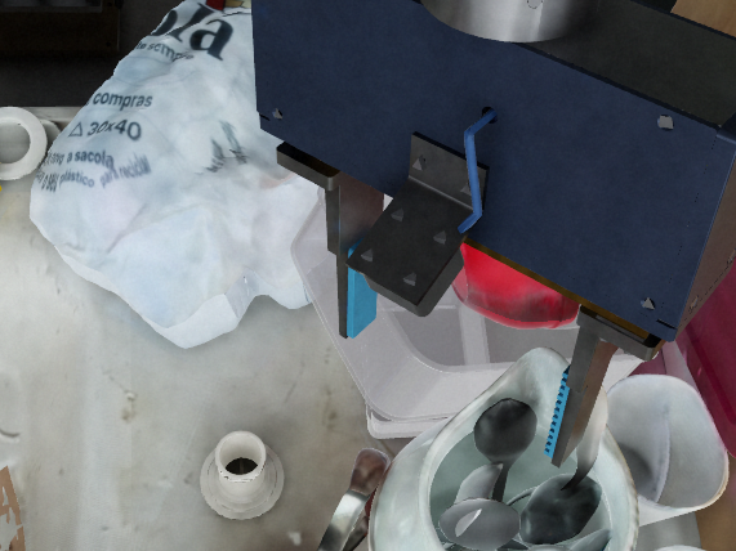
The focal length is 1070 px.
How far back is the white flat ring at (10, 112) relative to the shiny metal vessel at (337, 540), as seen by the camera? Close to 19.4 centimetres.
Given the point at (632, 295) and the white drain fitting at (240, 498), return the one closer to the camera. The point at (632, 295) is closer.
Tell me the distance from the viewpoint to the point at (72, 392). The point at (72, 392) sits about 69.4 centimetres away.
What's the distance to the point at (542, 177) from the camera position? 30.2 centimetres or so.
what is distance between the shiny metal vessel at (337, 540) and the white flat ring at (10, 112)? Close to 38.7 centimetres.
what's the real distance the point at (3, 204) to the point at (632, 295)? 52.6 centimetres or so.
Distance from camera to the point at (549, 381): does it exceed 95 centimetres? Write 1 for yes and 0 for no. 0
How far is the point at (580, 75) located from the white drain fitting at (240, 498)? About 42.8 centimetres.
